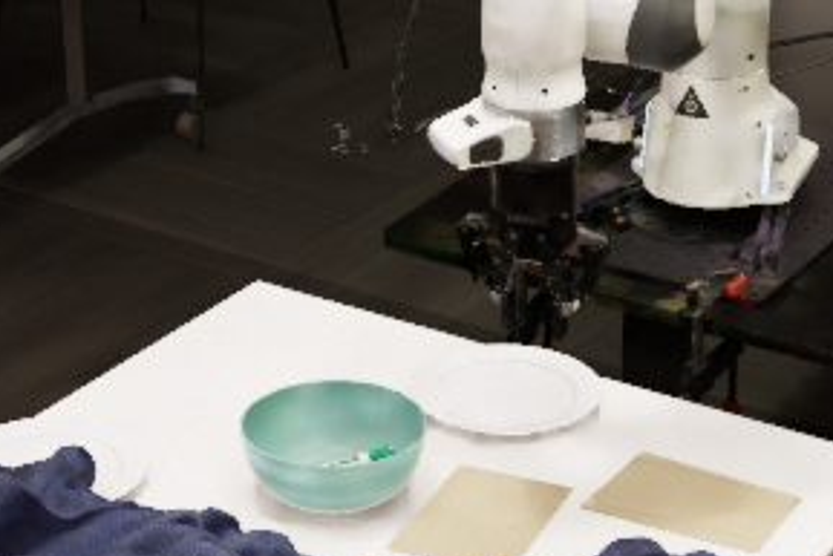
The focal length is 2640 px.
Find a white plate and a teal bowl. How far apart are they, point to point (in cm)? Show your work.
White plate: at (456, 384), depth ≈ 259.9 cm
Teal bowl: at (295, 413), depth ≈ 246.2 cm
Difference in the image plane ≈ 15.5 cm
Depth difference = 259.9 − 246.2 = 13.7 cm
Total distance = √(difference in the image plane² + depth difference²) = √(15.5² + 13.7²) = 20.7 cm
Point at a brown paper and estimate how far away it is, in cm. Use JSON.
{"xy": [502, 525], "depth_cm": 235.9}
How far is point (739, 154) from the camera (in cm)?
278.4
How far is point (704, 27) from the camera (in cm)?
222.0
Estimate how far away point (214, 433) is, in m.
2.514
